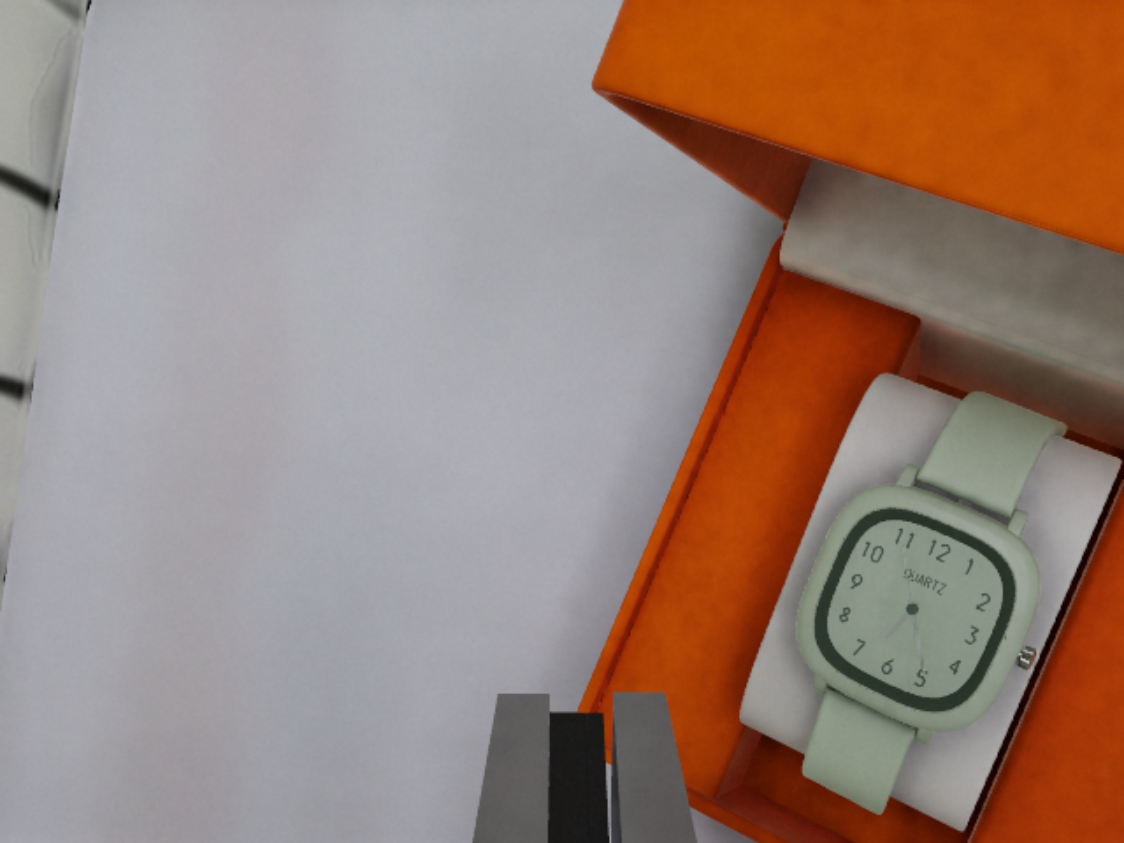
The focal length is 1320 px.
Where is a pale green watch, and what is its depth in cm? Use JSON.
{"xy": [951, 601], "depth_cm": 21.0}
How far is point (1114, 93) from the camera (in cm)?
13.0
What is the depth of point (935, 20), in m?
0.137
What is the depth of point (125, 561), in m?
0.323
